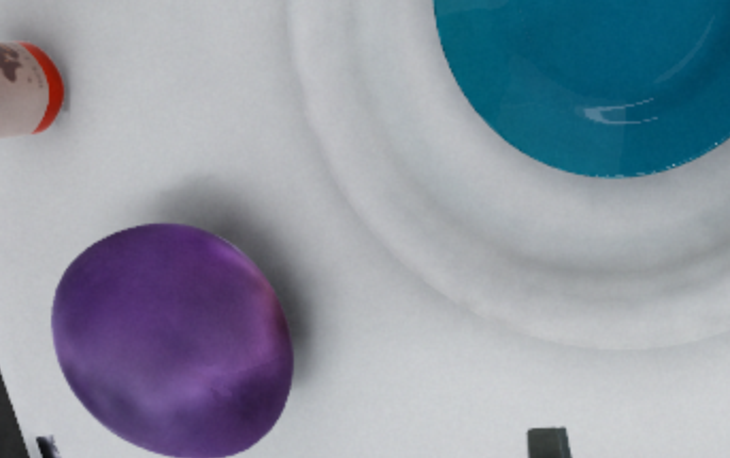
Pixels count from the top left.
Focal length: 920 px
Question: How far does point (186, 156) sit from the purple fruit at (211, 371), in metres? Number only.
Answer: 0.085

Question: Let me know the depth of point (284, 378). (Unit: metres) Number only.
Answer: 0.288

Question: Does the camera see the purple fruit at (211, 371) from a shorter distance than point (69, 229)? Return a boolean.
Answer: true

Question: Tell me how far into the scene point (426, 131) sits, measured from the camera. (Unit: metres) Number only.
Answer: 0.275

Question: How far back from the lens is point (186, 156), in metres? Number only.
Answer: 0.322

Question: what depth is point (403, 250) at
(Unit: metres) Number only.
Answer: 0.266

